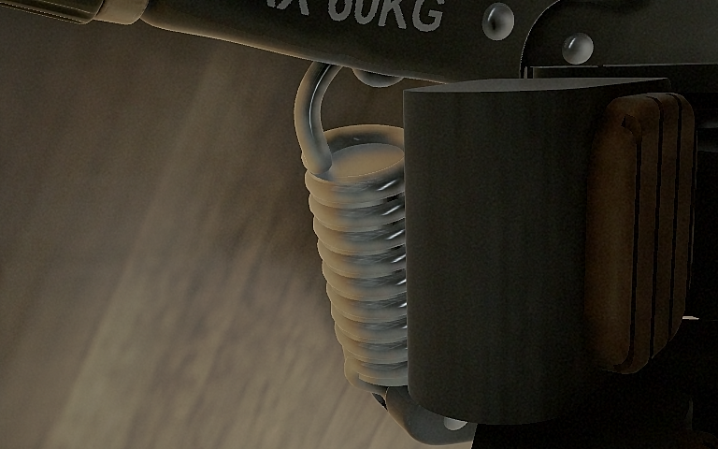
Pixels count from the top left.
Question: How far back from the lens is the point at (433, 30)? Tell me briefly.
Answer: About 8.7 centimeters.

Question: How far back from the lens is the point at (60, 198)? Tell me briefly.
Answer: About 11.9 centimeters.

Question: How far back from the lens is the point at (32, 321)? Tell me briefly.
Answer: About 12.3 centimeters.

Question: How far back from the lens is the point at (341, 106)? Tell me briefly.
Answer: About 13.2 centimeters.

